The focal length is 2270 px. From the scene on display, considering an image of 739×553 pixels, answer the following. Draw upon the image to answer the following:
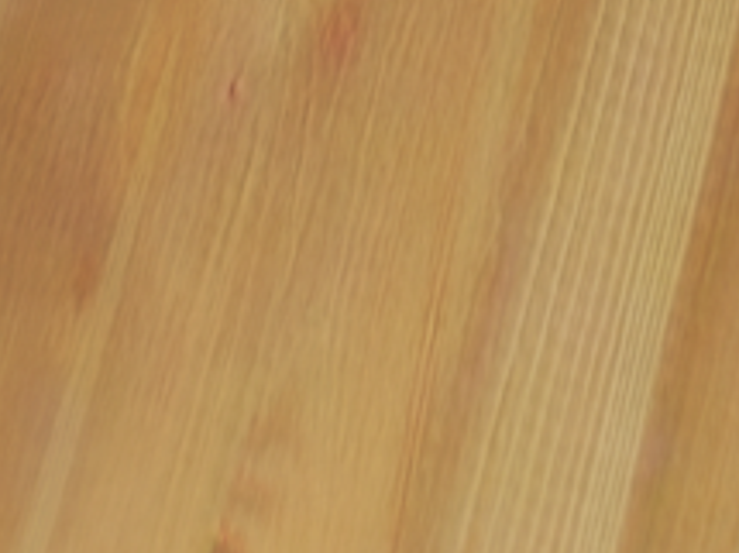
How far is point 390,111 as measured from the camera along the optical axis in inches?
23.63

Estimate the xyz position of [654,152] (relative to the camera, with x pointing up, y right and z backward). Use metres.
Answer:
(0.034, 0.077, -0.627)

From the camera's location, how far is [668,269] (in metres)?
0.620

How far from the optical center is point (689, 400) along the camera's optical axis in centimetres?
61.3

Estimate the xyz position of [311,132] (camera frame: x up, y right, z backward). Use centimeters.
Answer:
(3.7, -1.5, -59.1)

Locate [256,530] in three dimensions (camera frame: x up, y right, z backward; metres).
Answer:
(-0.063, -0.028, -0.561)

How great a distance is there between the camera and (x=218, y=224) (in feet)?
1.887

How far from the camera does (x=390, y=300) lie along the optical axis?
588mm

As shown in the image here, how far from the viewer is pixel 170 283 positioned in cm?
56.7

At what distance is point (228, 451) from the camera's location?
563 millimetres

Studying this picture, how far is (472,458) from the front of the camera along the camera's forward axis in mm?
586

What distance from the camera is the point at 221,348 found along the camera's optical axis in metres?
0.568
